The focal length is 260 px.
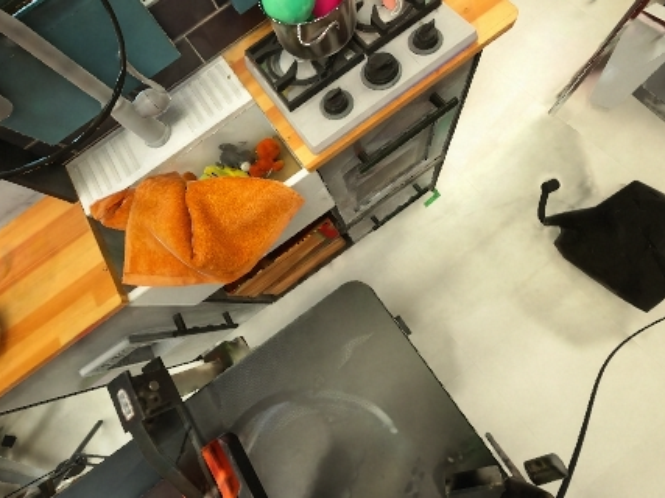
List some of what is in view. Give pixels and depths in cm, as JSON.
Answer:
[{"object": "orange cloth", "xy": [204, 241], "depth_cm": 37.1}, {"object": "large pot", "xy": [318, 47], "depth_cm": 35.3}, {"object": "stove knob", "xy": [385, 70], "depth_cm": 35.7}, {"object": "orange plush toy", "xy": [265, 154], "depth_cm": 47.6}, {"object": "gray plush toy", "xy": [231, 157], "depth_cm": 47.8}, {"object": "grey faucet spout", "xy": [84, 83], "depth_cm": 35.0}]

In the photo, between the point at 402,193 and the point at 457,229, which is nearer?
the point at 402,193

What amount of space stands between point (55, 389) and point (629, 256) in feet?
4.453

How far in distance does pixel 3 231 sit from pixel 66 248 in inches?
5.37

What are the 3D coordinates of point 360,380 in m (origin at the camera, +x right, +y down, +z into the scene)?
(0.021, 0.093, 0.184)

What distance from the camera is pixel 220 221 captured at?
1.307 ft

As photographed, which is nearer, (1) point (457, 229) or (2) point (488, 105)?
(1) point (457, 229)

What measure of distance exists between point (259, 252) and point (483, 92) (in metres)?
1.056

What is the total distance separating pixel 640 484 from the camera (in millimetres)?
616

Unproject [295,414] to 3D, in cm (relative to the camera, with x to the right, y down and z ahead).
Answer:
(-2.5, 11.8, 18.9)

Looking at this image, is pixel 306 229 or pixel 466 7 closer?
pixel 466 7

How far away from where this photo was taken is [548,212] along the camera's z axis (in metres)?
0.806

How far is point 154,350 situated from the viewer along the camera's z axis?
0.666 metres

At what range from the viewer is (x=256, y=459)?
0.189 metres

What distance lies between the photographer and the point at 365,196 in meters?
0.634

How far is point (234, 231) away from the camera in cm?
40.5

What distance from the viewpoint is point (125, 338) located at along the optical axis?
1.704ft

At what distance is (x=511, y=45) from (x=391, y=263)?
98.2 centimetres
